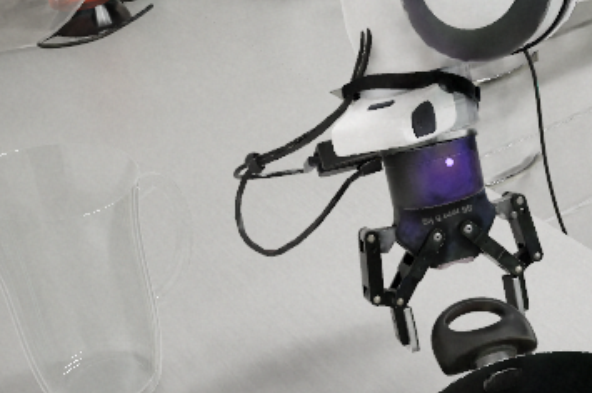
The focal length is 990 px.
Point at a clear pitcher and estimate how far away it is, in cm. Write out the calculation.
Location: (79, 322)
Edges: (47, 145), (153, 389)
Apparent size = sqrt((153 - 47)^2 + (389 - 145)^2) = 266 px
Actual size: about 22.8 cm
Distance = focal length * actual size / apparent size = 990 * 22.8 / 266 = 84.9 cm
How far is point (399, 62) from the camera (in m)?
0.73
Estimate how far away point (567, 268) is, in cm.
100.4
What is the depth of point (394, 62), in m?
0.73
